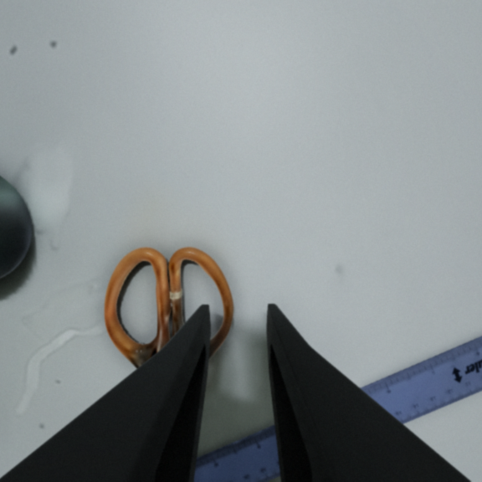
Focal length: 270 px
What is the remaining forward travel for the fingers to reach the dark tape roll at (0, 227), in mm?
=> Looks like 24 millimeters.
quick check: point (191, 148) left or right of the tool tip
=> For point (191, 148), it's left.
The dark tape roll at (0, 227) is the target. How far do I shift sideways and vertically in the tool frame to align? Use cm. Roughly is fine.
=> You'd move 10 centimeters left and 3 centimeters up.
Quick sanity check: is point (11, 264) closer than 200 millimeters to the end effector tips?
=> yes
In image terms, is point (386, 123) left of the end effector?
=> no
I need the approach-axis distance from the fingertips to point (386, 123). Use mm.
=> Roughly 56 millimeters ahead of the tips.
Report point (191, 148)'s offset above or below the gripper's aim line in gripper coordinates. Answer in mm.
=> The gripper should go 56 millimeters up.
